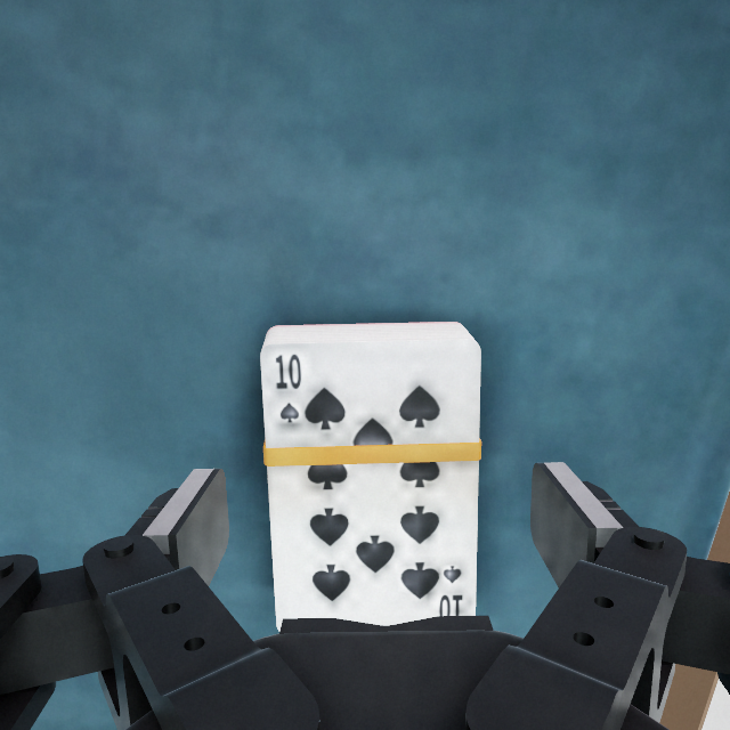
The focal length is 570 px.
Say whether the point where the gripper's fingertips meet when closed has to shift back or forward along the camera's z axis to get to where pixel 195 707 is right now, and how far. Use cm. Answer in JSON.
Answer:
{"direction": "back", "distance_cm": 9.4}

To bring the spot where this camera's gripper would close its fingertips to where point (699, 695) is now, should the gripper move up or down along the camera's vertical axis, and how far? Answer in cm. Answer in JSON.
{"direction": "down", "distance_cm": 30.5}

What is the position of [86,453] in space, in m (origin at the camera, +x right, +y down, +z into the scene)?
(-0.084, 0.027, 0.173)

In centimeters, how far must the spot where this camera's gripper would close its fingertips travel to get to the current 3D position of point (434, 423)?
2.4

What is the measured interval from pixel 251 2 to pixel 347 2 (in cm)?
2.5

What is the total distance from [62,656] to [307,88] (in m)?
0.14

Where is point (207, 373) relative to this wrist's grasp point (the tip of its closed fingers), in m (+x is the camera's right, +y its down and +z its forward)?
(-0.050, -0.032, 0.016)

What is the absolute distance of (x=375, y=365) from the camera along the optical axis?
5.89 inches

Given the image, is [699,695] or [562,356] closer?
[562,356]

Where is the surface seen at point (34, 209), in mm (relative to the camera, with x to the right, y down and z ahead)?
(-91, -43, 158)

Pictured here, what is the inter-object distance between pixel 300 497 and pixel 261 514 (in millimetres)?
26

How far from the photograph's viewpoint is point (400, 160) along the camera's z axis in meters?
0.16

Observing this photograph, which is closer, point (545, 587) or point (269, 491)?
point (269, 491)

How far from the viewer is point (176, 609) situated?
80 millimetres

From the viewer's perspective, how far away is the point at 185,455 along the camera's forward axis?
0.17 meters

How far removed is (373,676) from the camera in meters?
0.07

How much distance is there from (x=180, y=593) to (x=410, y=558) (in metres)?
0.09

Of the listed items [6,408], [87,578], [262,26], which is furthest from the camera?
[6,408]

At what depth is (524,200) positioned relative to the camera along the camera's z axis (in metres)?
0.16

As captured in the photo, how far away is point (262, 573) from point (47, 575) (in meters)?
0.09

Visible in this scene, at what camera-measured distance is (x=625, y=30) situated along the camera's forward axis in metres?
0.15

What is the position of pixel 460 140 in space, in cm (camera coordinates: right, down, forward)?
(2.6, -6.0, 15.5)

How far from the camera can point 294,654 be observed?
7.8 cm

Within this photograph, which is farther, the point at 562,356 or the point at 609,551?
the point at 562,356

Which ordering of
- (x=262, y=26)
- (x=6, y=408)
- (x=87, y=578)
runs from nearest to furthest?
(x=87, y=578) < (x=262, y=26) < (x=6, y=408)

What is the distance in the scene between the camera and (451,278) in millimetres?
162

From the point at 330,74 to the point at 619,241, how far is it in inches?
3.59
